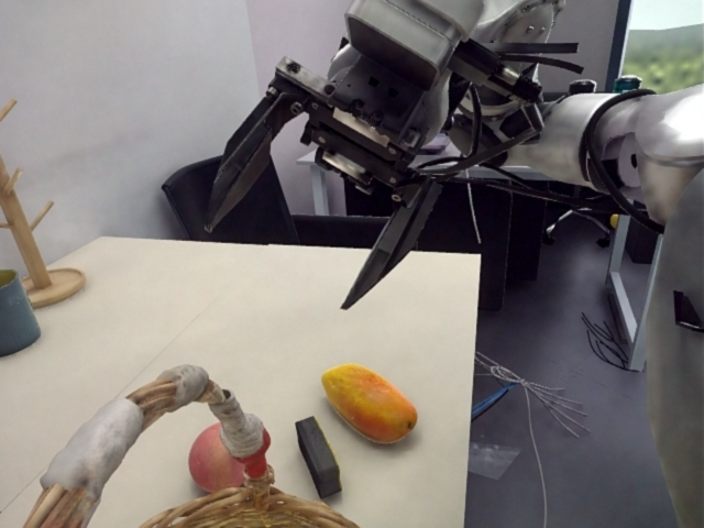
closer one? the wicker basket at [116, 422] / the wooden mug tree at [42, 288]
The wicker basket

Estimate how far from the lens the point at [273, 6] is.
1.764 meters

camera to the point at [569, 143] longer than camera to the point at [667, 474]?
Yes

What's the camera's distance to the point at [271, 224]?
1.441 meters

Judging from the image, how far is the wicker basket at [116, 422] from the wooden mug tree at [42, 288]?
0.788 meters

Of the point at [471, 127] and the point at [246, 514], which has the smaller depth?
The point at [246, 514]

